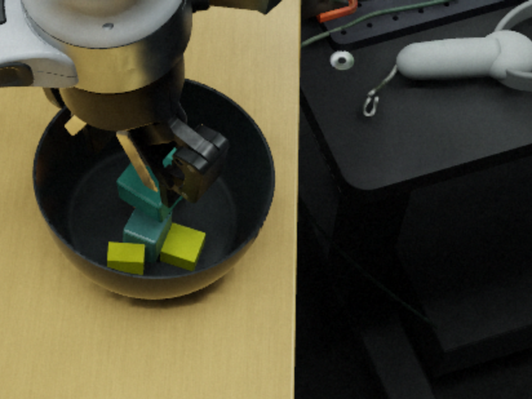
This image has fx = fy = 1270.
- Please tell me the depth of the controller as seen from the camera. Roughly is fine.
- 111 centimetres
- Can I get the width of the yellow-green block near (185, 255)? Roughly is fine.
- 3 centimetres
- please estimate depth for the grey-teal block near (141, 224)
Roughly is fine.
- 90 centimetres
